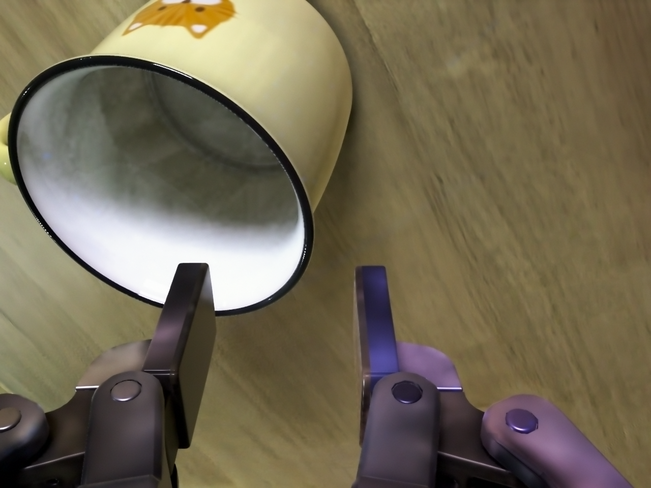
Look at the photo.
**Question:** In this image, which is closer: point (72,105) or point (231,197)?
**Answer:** point (72,105)

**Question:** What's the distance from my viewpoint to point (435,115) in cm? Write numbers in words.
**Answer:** twenty-five centimetres

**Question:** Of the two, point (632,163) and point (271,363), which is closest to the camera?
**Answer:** point (632,163)

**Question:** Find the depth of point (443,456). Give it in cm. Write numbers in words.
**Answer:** eleven centimetres

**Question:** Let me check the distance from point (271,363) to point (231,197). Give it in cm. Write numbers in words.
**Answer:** fifteen centimetres

